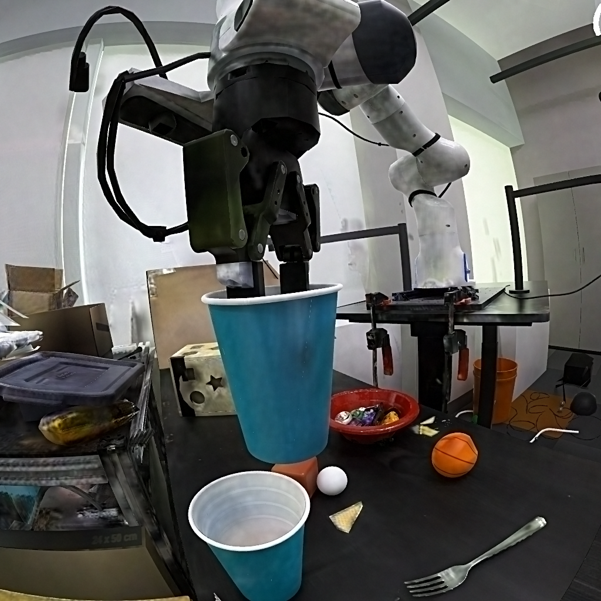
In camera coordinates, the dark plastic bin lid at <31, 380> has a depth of 38.8 centimeters.
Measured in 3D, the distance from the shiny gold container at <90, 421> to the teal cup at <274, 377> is 37.1 centimeters.
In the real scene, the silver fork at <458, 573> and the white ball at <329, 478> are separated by 19.6 centimeters, point to point.
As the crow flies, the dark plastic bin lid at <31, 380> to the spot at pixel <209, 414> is 38.3 centimeters.
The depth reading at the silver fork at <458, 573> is 17.7 centimeters.
